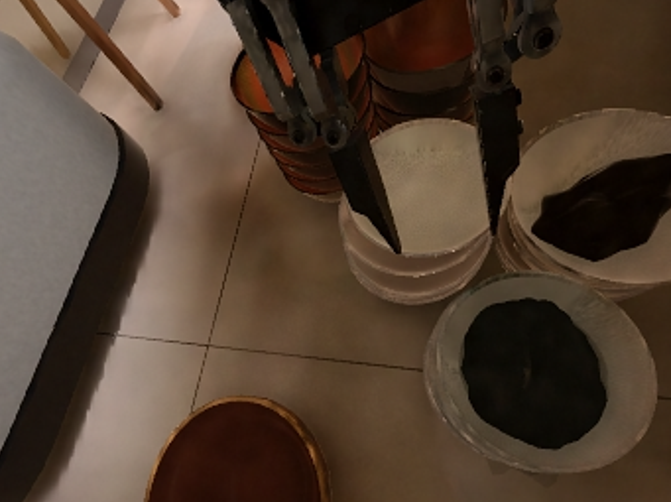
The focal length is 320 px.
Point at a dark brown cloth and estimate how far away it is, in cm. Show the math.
Pixel: (593, 203)
Endpoints: (592, 171), (630, 247)
Size in pixels = √((630 - 592)² + (247 - 171)²) = 85 px
Actual size ≈ 6.4 cm
Distance = focal length × actual size / size in pixels = 320 × 6.4 / 85 = 24.1 cm
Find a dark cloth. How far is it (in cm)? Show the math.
Pixel: (549, 361)
Endpoints: (485, 421), (580, 326)
Size in pixels = √((580 - 485)² + (421 - 326)²) = 134 px
Actual size ≈ 8.9 cm
Distance = focal length × actual size / size in pixels = 320 × 8.9 / 134 = 21.3 cm
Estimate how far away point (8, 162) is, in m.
0.30
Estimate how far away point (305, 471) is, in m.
0.31
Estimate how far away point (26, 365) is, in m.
0.33
